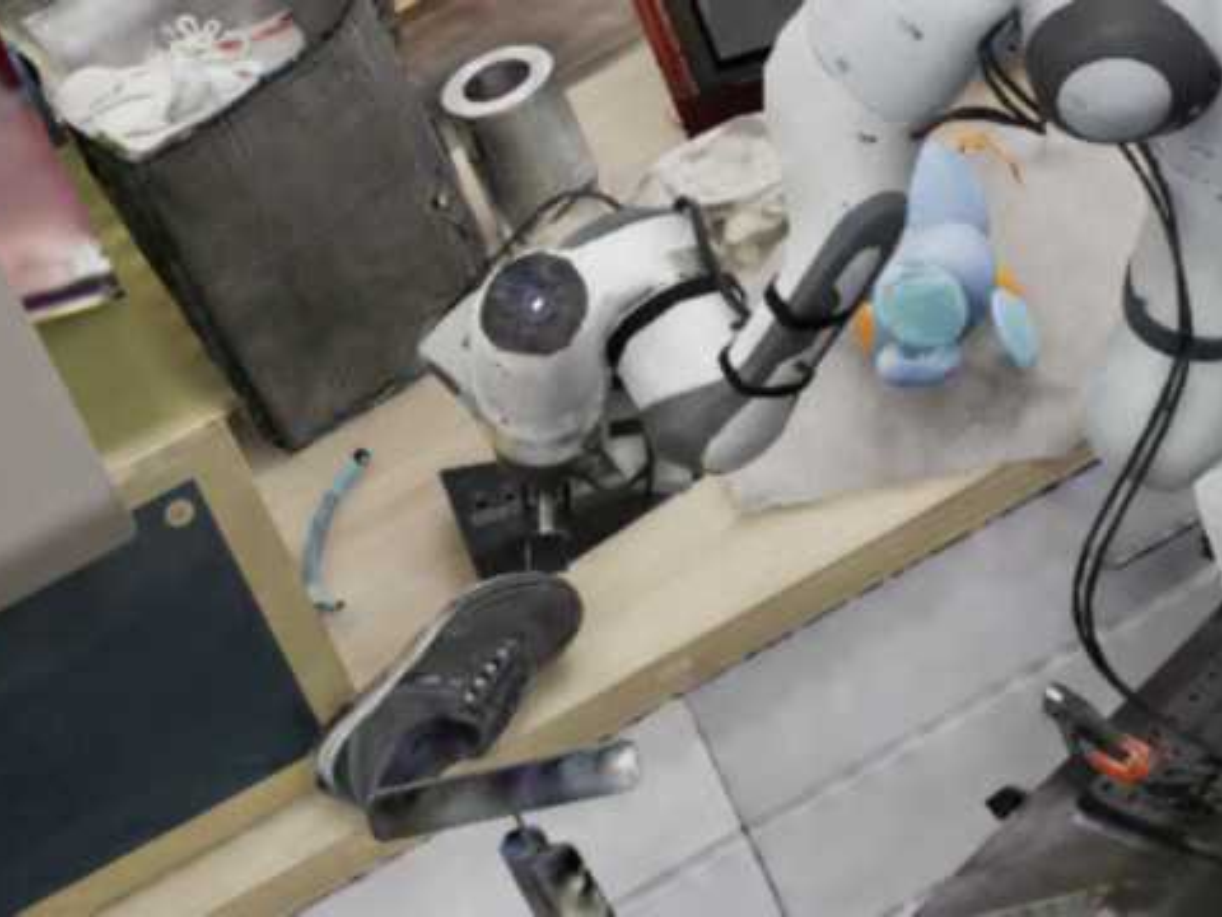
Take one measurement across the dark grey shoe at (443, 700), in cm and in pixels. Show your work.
Real size: about 23.8 cm
Edge pixels: (339, 802), (567, 580)
Size in pixels = sqrt((567 - 339)^2 + (802 - 580)^2) = 318 px
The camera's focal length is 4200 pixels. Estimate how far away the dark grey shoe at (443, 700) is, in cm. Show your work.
Distance from the camera = focal length * real size / size in pixels = 4200 * 23.8 / 318 = 314.3 cm
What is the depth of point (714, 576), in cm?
320.3
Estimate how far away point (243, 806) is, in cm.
314.1
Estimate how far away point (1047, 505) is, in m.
3.232
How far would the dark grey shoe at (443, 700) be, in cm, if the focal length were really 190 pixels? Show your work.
Distance from the camera = focal length * real size / size in pixels = 190 * 23.8 / 318 = 14.2 cm
